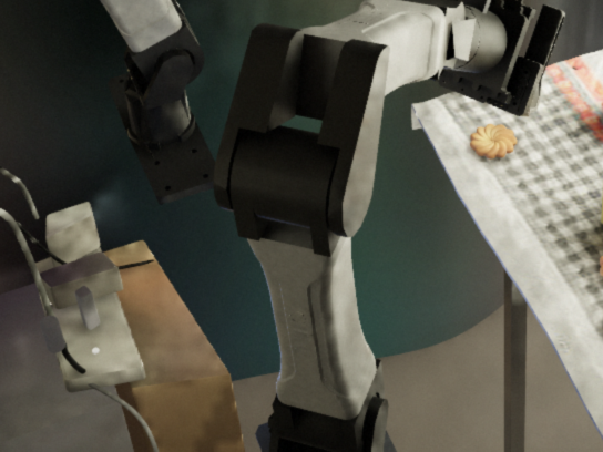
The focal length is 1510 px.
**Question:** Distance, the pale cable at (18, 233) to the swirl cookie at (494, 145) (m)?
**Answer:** ~0.49 m

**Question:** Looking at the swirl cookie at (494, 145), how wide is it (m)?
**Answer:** ~0.05 m

